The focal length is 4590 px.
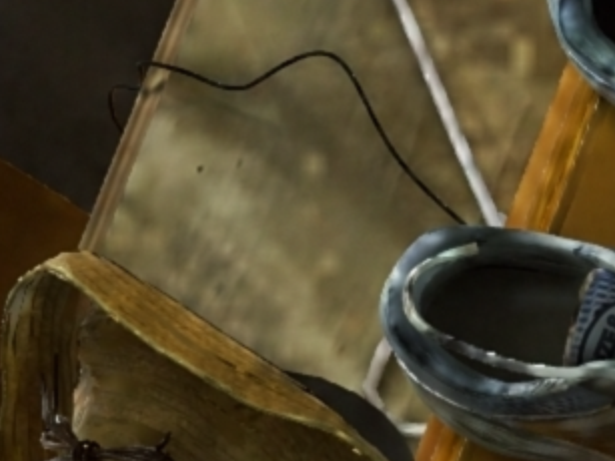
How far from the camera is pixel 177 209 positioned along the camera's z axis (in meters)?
2.296

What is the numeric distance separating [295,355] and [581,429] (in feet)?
1.831

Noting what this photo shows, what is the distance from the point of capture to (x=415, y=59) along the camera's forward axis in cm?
227.6

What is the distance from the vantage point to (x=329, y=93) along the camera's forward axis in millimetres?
2285

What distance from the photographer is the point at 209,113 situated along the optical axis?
229.9 centimetres

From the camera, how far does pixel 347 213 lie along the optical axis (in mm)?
2273

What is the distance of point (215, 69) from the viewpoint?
2302 mm

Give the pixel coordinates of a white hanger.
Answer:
(457, 143)

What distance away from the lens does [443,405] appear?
5.815 feet

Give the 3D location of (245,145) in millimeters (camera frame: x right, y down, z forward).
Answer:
(-31, -42, 2292)

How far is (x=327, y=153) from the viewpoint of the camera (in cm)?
228.0

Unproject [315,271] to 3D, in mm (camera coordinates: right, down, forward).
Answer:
(4, 20, 2273)

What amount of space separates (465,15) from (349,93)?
70 mm
